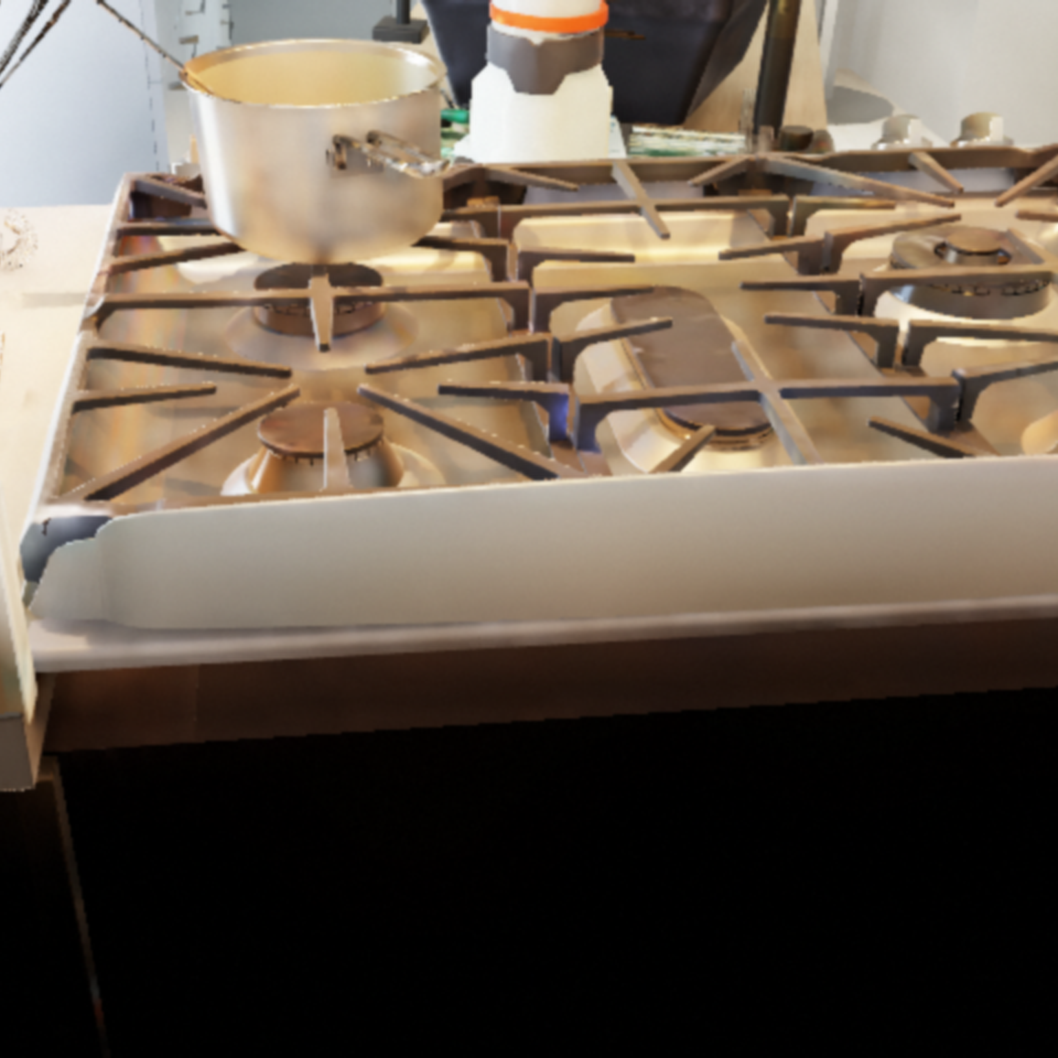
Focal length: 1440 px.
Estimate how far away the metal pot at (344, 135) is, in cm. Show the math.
Physical size: about 15.5 cm
Edge pixels: (198, 156), (440, 145)
Size in pixels = sqrt((440 - 198)^2 + (156 - 145)^2) = 242 px
Distance = focal length * physical size / size in pixels = 1440 * 15.5 / 242 = 92.2 cm
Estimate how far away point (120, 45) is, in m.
2.141
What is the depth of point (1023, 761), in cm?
71.4
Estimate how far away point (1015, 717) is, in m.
0.698
